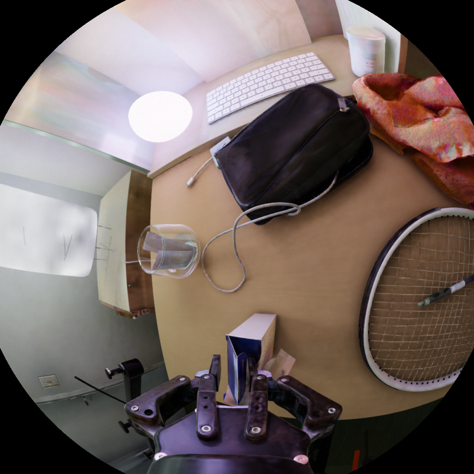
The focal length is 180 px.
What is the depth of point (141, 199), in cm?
64.7
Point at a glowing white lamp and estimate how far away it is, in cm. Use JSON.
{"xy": [169, 115], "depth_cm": 31.9}
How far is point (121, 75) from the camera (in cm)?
29.4
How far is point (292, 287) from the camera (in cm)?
24.1
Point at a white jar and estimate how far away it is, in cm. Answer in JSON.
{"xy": [358, 73], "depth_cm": 17.2}
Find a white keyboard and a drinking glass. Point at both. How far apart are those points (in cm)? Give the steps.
White keyboard: at (302, 67), depth: about 22.9 cm
Drinking glass: at (175, 246), depth: about 25.7 cm
Offset across the image: about 41.5 cm
Depth offset = 25.7 - 22.9 = 2.8 cm
Straight-line distance = sqrt(offset across the image^2 + depth offset^2) = sqrt(41.5^2 + 2.8^2) = 41.6 cm
